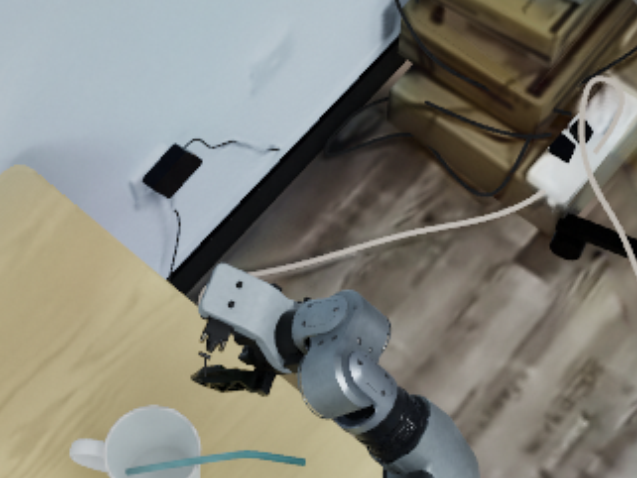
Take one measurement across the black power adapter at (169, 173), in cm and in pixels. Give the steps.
True span ≈ 7.3 cm
Endpoints: (155, 190), (190, 151)
Span in the image = √((190 − 155)² + (190 − 151)²) = 52 px
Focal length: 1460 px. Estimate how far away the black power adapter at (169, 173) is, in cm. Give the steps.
Depth = focal length × true span ÷ span in the image = 1460 × 7.3 ÷ 52 = 205.0 cm
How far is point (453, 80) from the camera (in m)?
2.389
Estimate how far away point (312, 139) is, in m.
2.428
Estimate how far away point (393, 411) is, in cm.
119.1
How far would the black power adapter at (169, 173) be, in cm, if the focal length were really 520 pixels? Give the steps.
Depth = focal length × true span ÷ span in the image = 520 × 7.3 ÷ 52 = 73.0 cm
